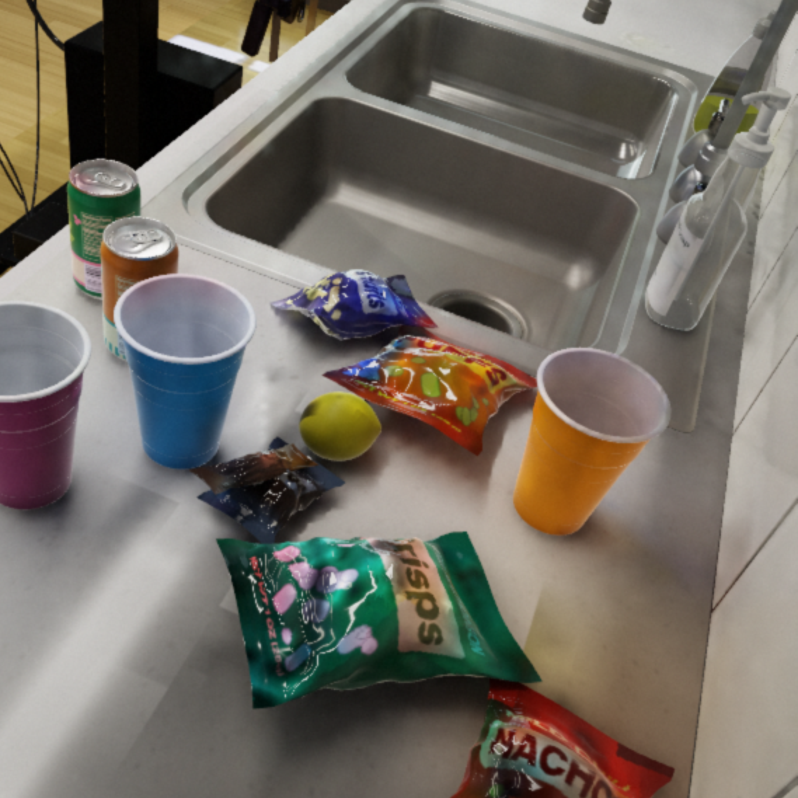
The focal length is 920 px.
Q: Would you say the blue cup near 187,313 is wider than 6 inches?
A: no
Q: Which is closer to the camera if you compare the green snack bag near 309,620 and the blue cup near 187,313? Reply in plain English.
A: The green snack bag, it seems.
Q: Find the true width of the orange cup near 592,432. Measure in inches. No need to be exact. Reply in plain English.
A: 3 inches or so.
